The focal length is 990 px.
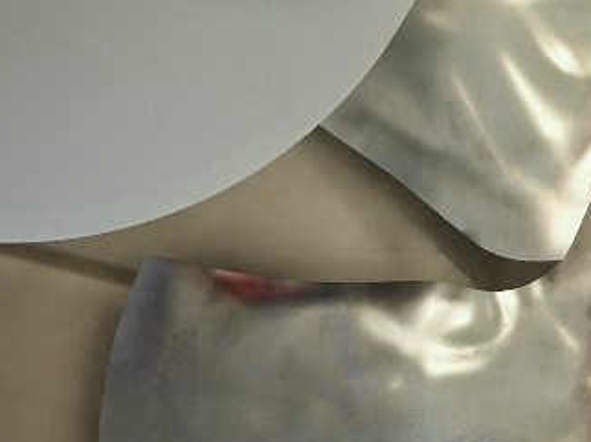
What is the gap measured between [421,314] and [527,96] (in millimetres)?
29

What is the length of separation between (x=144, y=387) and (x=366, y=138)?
41mm

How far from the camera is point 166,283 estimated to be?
0.119 metres

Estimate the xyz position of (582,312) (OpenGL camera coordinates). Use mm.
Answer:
(36, -11, -120)

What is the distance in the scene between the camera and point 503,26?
119 mm

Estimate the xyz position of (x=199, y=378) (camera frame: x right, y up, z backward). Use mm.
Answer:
(-12, -19, -122)

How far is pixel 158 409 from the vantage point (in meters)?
0.123

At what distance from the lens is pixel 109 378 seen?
0.403 feet

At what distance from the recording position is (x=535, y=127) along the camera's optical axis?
0.381 ft

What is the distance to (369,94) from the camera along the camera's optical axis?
0.123 meters

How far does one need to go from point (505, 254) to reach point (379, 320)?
1.7 centimetres

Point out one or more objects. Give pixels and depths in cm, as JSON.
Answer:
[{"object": "silver wrapper", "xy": [259, 378], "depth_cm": 12.0}]

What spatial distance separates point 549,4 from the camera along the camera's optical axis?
11.9 centimetres

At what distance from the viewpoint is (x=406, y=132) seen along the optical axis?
121mm
